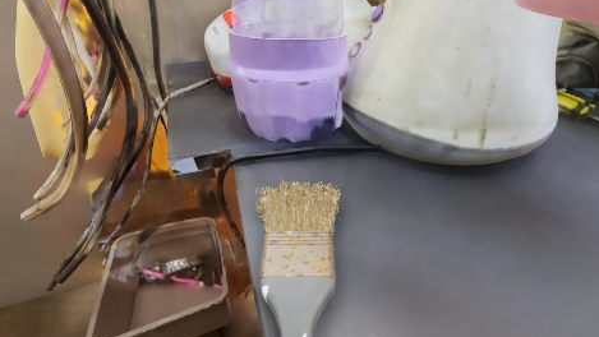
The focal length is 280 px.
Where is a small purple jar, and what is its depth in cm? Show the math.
Pixel: (263, 87)
Edges: (232, 84), (343, 87)
Size in pixels = sqrt((343 - 232)**2 + (87 - 84)**2) = 111 px
Actual size ~ 9.8 cm
Distance from the camera = focal length * actual size / size in pixels = 280 * 9.8 / 111 = 24.7 cm
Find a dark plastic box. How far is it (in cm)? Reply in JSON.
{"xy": [133, 304], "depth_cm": 54.1}
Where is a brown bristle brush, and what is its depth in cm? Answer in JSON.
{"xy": [294, 286], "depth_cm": 14.2}
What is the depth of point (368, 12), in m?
0.33
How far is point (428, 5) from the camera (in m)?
0.21
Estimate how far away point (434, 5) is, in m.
0.21
